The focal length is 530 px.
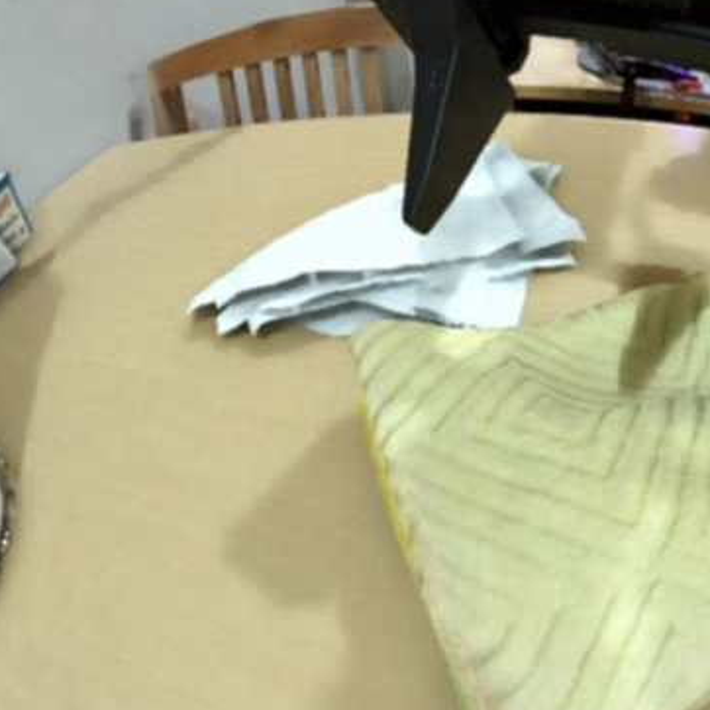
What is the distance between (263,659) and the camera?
0.169 meters

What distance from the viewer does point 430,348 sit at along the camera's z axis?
181mm

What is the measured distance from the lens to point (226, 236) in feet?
1.305

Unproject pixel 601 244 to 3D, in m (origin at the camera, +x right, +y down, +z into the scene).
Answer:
(0.149, -0.069, 0.297)

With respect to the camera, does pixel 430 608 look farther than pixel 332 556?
No

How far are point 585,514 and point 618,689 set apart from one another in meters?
0.047

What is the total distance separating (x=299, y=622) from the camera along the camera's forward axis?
177 mm

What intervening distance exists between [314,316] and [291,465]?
0.098 m

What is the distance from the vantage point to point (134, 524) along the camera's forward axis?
0.735ft

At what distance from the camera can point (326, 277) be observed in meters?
0.300

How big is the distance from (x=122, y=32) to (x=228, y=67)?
0.209 m

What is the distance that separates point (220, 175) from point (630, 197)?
37.4 centimetres

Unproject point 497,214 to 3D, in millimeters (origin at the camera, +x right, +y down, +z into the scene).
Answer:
(87, -88, 316)

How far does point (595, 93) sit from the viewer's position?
514mm

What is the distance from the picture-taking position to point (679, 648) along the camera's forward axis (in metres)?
0.102

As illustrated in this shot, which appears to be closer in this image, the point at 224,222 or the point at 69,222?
the point at 224,222

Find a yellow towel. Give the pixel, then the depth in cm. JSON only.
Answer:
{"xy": [679, 454], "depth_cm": 13.7}

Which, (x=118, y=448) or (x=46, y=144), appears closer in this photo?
(x=118, y=448)
